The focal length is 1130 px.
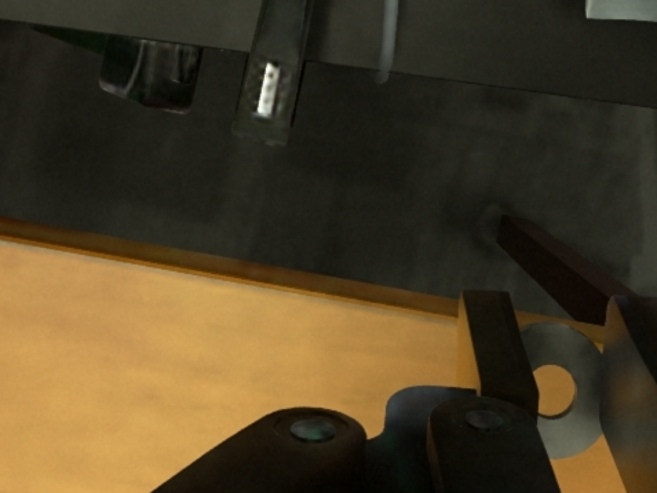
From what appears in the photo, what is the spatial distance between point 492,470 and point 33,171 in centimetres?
109.7

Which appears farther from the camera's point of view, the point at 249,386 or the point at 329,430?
the point at 249,386

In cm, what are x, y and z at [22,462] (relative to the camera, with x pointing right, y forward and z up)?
(-7.8, 29.9, -5.5)

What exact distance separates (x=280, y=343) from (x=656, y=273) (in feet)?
3.146

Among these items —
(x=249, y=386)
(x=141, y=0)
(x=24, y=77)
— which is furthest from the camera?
(x=24, y=77)

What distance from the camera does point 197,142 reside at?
1158 millimetres

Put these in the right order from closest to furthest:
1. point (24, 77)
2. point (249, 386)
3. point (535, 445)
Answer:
point (535, 445)
point (249, 386)
point (24, 77)

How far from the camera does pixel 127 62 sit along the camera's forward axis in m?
0.451

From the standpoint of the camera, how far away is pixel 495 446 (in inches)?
4.72

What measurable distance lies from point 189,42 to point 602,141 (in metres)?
0.812

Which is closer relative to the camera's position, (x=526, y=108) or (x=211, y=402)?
(x=211, y=402)

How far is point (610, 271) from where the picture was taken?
118.3cm

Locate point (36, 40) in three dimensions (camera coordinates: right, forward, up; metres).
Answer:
(-0.291, 1.141, 0.206)

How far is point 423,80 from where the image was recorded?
1149 mm

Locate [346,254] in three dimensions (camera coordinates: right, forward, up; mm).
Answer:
(19, 1178, -8)

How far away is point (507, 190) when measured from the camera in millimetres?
1168

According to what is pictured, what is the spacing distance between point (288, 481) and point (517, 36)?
341mm

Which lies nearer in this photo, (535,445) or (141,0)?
(535,445)

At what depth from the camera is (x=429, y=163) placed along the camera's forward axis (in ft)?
3.815

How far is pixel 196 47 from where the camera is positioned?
0.435m

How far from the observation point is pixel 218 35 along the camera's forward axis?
1.388 feet

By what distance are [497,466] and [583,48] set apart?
0.338m
